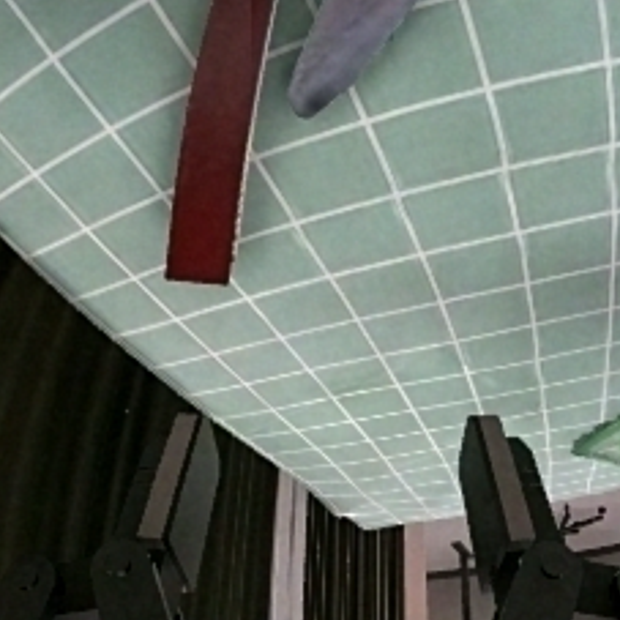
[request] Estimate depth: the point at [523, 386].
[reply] Roughly 335 millimeters from the viewpoint.
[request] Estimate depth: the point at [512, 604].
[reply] Roughly 75 millimeters from the viewpoint.
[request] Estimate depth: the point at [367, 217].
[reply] Roughly 226 millimeters from the viewpoint.
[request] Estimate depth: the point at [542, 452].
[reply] Roughly 421 millimeters from the viewpoint.
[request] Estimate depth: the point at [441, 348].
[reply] Roughly 303 millimeters from the viewpoint.
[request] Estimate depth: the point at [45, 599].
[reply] Roughly 78 millimeters from the viewpoint.
